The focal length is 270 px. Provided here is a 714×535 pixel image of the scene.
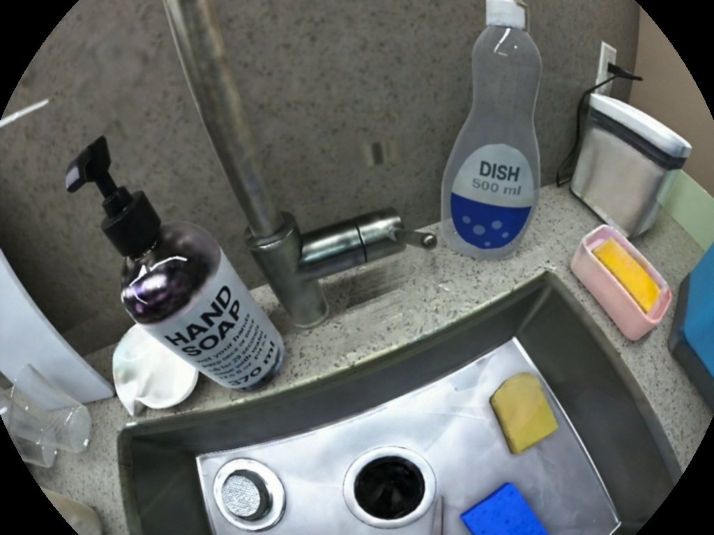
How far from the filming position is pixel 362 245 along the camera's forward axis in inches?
7.42

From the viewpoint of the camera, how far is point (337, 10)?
0.125 meters

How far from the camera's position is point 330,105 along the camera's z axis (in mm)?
179

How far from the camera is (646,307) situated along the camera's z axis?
0.148 metres

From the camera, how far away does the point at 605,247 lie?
20.5 centimetres

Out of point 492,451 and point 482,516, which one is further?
point 492,451

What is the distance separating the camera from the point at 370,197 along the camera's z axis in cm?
25.4

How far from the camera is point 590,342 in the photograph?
0.667 ft

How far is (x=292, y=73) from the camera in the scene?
151 millimetres

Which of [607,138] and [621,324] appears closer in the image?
[621,324]

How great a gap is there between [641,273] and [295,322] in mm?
375

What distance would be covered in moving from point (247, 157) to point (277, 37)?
0.098 m

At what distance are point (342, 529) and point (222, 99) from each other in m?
0.423

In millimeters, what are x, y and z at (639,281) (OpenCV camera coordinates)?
(300, 15, 167)

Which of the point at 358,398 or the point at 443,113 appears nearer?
the point at 443,113

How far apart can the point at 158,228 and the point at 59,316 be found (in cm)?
29.3

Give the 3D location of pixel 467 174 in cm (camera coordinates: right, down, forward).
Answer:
(9.3, -7.8, 20.1)
